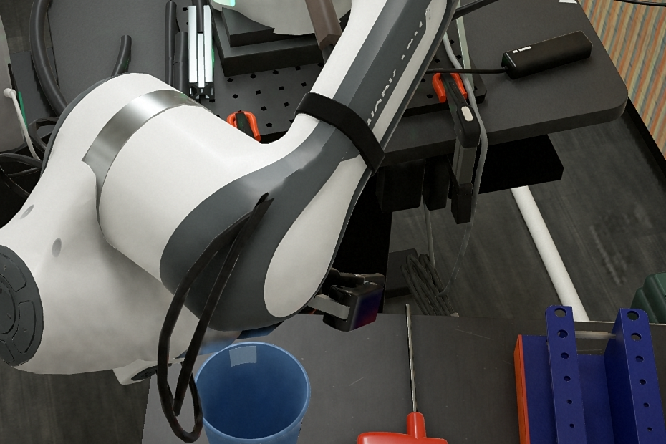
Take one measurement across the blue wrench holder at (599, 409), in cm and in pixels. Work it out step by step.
Actual size ≈ 12.8 cm
Edges: (515, 381), (658, 381)
Size in pixels = 658 − 515 = 143 px
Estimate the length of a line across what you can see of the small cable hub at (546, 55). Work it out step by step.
Actual size ≈ 3.2 cm
Edges: (542, 40), (550, 68)
Size in pixels = √((550 − 542)² + (68 − 40)²) = 29 px
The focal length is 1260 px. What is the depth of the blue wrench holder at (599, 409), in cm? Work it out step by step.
Depth = focal length × actual size ÷ size in pixels = 1260 × 12.8 ÷ 143 = 112.8 cm
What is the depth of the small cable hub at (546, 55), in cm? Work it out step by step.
Depth = focal length × actual size ÷ size in pixels = 1260 × 3.2 ÷ 29 = 139.0 cm
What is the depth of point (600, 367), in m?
1.156
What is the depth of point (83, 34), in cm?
143.5
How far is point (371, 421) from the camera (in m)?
1.124
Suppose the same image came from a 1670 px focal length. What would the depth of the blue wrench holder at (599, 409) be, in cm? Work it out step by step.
Depth = focal length × actual size ÷ size in pixels = 1670 × 12.8 ÷ 143 = 149.5 cm
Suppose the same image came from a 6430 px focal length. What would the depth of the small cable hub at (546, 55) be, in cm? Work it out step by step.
Depth = focal length × actual size ÷ size in pixels = 6430 × 3.2 ÷ 29 = 709.5 cm
